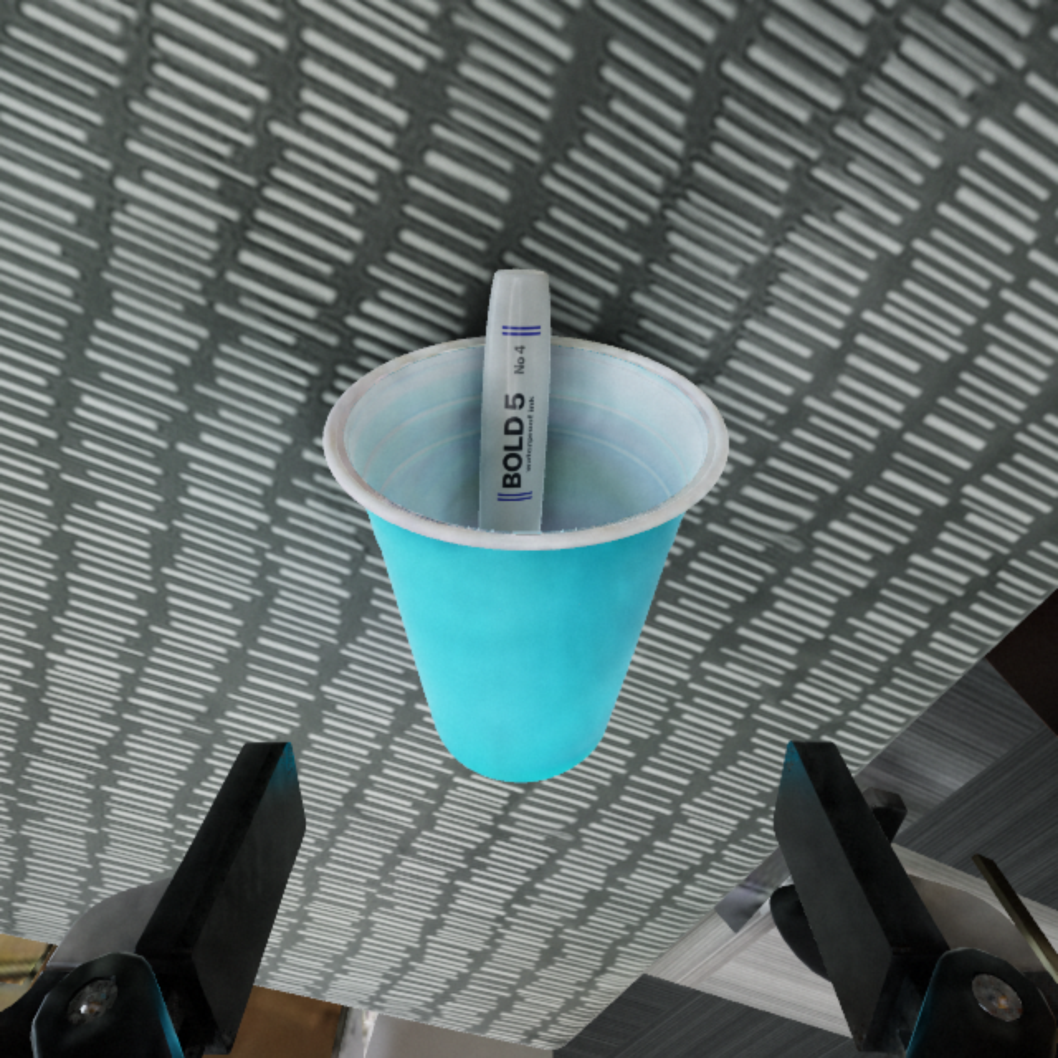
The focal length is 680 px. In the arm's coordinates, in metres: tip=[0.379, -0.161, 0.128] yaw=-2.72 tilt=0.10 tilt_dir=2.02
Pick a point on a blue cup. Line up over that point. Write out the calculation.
Blue cup: at (496, 640)
Where the gripper would land: (536, 626)
Offset right in the image ≈ -0.009 m
Offset up in the image ≈ -0.006 m
Image right, in the arm's axes = (cos(yaw), sin(yaw)) = (cos(-2.72), sin(-2.72)) = (-0.912, -0.409)
Image up, in the arm's axes = (-sin(yaw), cos(yaw)) = (0.409, -0.912)
Move = offset right × image right + offset up × image up = -0.009 × (-0.912, -0.409) + (-0.006) × (0.409, -0.912) = (0.006, 0.009) m
Target = tip + move = (0.379, -0.161) + (0.006, 0.009) = (0.385, -0.152) m
Distance to move = √(0.006² + 0.009²) = 0.011 m
Lined up to begin with (within 0.02 m)? 0.011 < 0.02, so yes
